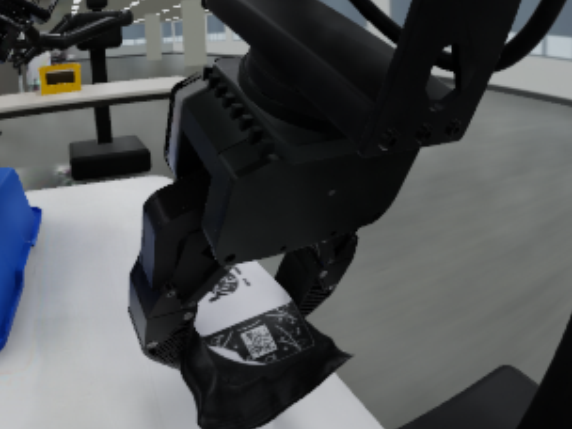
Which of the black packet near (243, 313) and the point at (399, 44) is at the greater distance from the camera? The black packet near (243, 313)
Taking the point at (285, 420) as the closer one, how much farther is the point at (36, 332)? Approx. 2.0 inches
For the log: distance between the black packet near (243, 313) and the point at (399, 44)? Approx. 6.9 inches
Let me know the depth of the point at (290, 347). Approx. 8.6 inches
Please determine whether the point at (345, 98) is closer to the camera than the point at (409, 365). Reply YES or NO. YES
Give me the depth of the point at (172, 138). Approx. 5.9 inches
